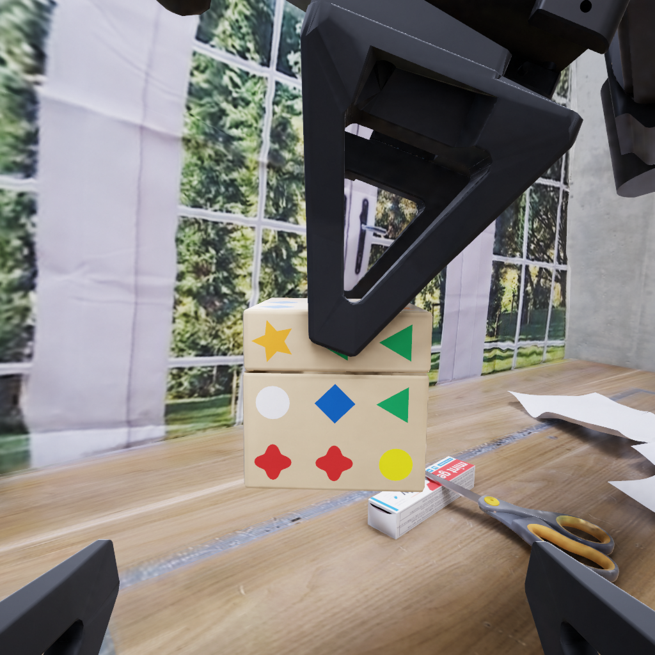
> Distance of the white paper sheet at pixel column 645, row 495 from the lens?
A) 480 mm
B) 332 mm
A)
> I wonder if the scissors at pixel column 524, row 518 is further away from the camera than the surface at column 38, row 352.
A) Yes
B) No
B)
> What's the distance to the surface at column 184, row 277 from the camera position?
A) 1107 mm
B) 327 mm
C) 601 mm
C)
> Let me know the depth of the surface at column 594, row 2.
A) 97 mm
B) 43 mm
C) 64 mm
A)
> Tell which is farther away: the surface at column 560, row 304 or the surface at column 401, row 286.
A) the surface at column 560, row 304
B) the surface at column 401, row 286
A)
> How far away from the viewer does the surface at column 209, row 0 sit?
A) 145 mm
B) 79 mm
A)
> Work out how far the surface at column 581, row 268 is from the camera's viewpoint.
A) 2368 mm
B) 1254 mm
B)
